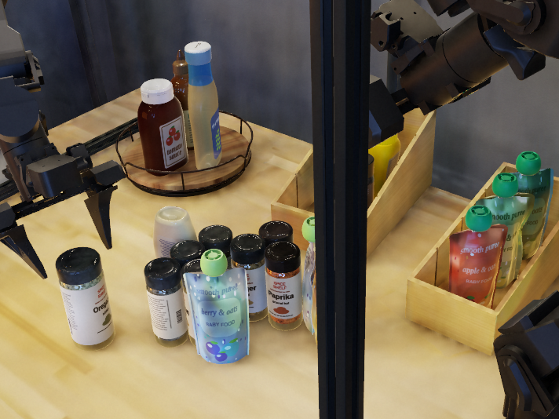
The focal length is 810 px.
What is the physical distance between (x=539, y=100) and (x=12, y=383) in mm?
944

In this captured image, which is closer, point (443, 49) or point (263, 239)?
point (443, 49)

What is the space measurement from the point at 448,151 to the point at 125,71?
88.8cm

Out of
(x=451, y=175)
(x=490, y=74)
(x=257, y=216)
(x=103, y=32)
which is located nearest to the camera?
(x=490, y=74)

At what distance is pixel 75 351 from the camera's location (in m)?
1.023

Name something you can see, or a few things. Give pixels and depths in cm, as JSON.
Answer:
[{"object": "round wooden tray", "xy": [132, 161], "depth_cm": 138.6}, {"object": "black capped spice jar", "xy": [292, 311], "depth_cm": 102.4}]

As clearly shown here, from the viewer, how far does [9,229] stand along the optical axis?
91.9cm

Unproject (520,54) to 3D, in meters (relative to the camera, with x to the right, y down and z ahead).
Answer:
(0.204, -0.132, 0.696)

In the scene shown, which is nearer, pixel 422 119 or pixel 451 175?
pixel 422 119

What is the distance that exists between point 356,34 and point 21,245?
699mm

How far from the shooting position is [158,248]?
1.056m

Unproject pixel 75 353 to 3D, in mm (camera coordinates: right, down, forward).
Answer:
(-260, 184, 1021)

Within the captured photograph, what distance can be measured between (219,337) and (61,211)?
471 millimetres

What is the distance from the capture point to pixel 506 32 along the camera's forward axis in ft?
2.230

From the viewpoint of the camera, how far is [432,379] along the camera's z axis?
962 millimetres

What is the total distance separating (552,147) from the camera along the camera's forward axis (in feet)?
4.567

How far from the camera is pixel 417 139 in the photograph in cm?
121.9

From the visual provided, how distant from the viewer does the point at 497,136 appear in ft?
4.780
